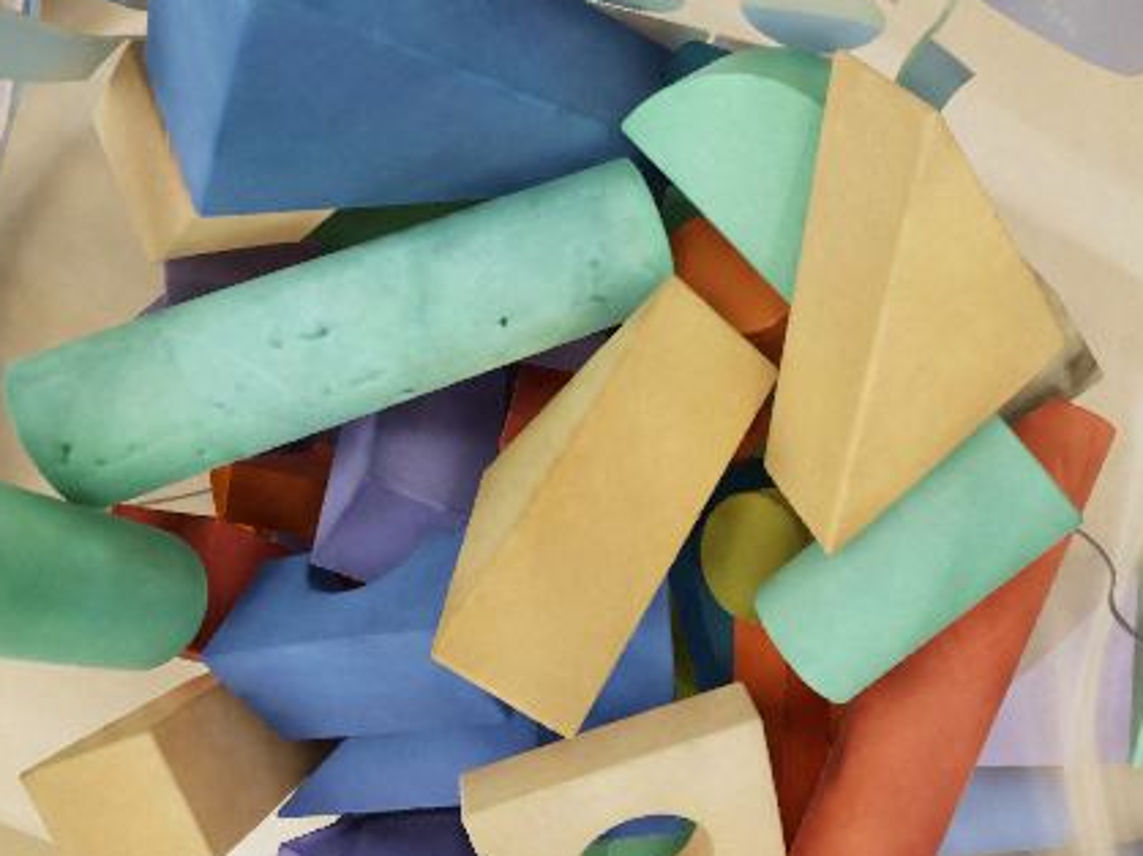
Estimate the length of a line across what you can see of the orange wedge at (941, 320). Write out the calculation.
Real span ≈ 6.2 cm
Edges: (794, 295), (1068, 342)
Span in pixels = sqrt((1068 - 794)^2 + (342 - 295)^2) = 278 px
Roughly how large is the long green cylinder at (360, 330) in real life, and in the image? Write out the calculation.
Real span ≈ 15.0 cm
Edges: (24, 446), (662, 227)
Span in pixels = sqrt((662 - 24)^2 + (446 - 227)^2) = 675 px
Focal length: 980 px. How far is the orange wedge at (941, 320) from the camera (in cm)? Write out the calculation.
Distance = focal length * real span / span in pixels = 980 * 6.2 / 278 = 21.9 cm
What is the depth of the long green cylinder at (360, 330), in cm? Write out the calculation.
Distance = focal length * real span / span in pixels = 980 * 15.0 / 675 = 21.8 cm
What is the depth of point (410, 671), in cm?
24.5
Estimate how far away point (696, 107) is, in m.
0.223
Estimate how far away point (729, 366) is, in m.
0.237
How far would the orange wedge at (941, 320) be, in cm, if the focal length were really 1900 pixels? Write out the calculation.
Distance = focal length * real span / span in pixels = 1900 * 6.2 / 278 = 42.4 cm
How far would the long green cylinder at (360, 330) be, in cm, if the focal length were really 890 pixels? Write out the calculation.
Distance = focal length * real span / span in pixels = 890 * 15.0 / 675 = 19.8 cm
